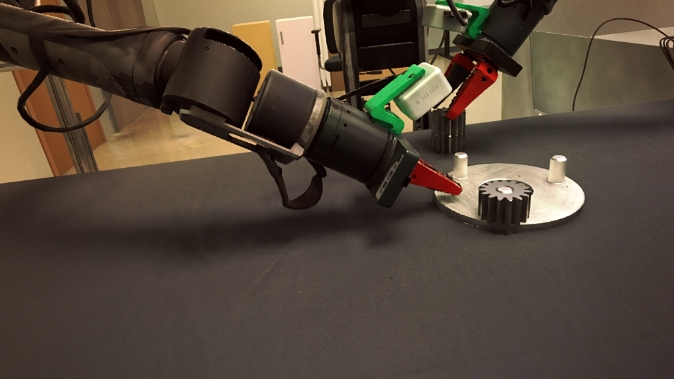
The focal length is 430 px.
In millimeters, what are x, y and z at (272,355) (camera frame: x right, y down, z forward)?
(-40, 104, 271)

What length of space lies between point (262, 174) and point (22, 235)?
265 millimetres

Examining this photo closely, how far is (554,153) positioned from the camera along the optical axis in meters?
0.519

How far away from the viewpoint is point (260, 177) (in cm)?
54.5

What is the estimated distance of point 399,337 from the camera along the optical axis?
275 mm

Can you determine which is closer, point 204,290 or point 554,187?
point 204,290

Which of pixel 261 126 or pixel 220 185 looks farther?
pixel 220 185

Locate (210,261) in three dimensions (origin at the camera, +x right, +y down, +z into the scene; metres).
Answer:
(-0.110, 0.063, 0.378)

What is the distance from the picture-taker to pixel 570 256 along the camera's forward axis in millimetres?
333

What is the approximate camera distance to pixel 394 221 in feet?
1.343

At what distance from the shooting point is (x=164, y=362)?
27.5cm

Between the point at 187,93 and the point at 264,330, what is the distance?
176mm

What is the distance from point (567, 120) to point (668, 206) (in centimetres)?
27.1

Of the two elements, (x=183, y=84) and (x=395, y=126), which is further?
(x=395, y=126)

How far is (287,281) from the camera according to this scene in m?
0.340

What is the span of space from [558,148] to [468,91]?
140 millimetres

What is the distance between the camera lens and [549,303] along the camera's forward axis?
288 mm
